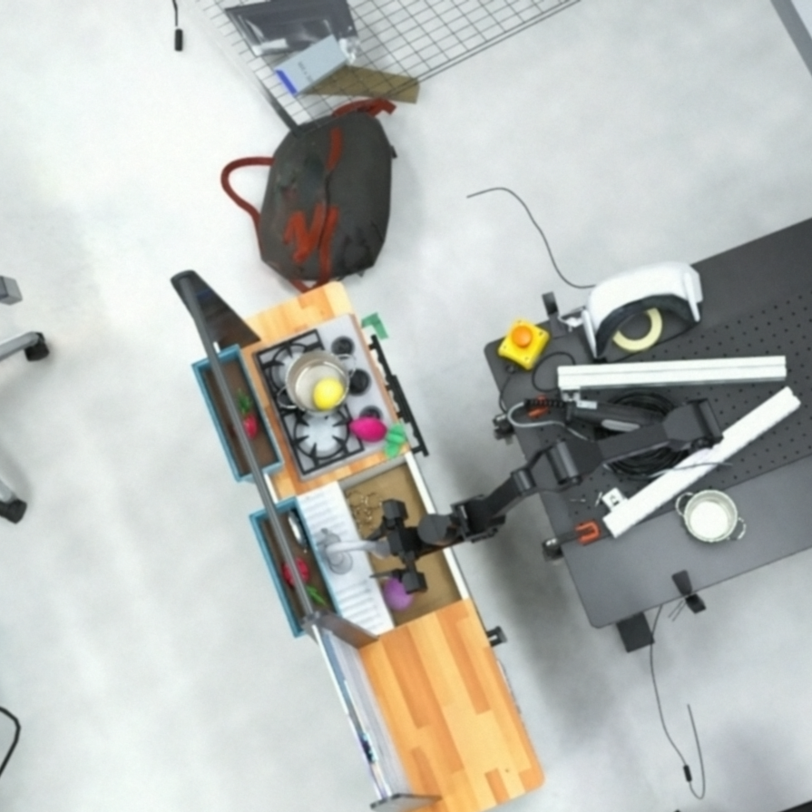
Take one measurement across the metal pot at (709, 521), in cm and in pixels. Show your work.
Physical size ~ 9.7 cm
Edge pixels: (688, 529), (733, 503)
Size in the image = sqrt((733 - 688)**2 + (529 - 503)**2) = 52 px
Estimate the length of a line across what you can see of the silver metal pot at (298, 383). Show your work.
Physical size ~ 13.3 cm
Edge pixels: (308, 414), (324, 350)
Size in the image = sqrt((324 - 308)**2 + (414 - 350)**2) = 66 px
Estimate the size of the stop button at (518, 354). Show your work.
Physical size ~ 10.4 cm
Edge pixels: (508, 372), (535, 326)
Size in the image = sqrt((535 - 508)**2 + (372 - 326)**2) = 53 px
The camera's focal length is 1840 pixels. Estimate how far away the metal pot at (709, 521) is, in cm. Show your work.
Depth = focal length * physical size / size in the image = 1840 * 9.7 / 52 = 343.2 cm
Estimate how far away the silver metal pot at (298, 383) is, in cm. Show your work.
Depth = focal length * physical size / size in the image = 1840 * 13.3 / 66 = 370.8 cm
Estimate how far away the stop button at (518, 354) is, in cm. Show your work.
Depth = focal length * physical size / size in the image = 1840 * 10.4 / 53 = 361.1 cm
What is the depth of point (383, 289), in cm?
440.9
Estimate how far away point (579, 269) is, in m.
4.369
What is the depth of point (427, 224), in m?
4.430
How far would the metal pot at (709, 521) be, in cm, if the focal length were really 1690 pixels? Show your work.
Depth = focal length * physical size / size in the image = 1690 * 9.7 / 52 = 315.2 cm
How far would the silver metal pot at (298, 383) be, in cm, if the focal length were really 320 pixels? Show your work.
Depth = focal length * physical size / size in the image = 320 * 13.3 / 66 = 64.5 cm
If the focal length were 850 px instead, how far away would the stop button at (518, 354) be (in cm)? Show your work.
Depth = focal length * physical size / size in the image = 850 * 10.4 / 53 = 166.8 cm
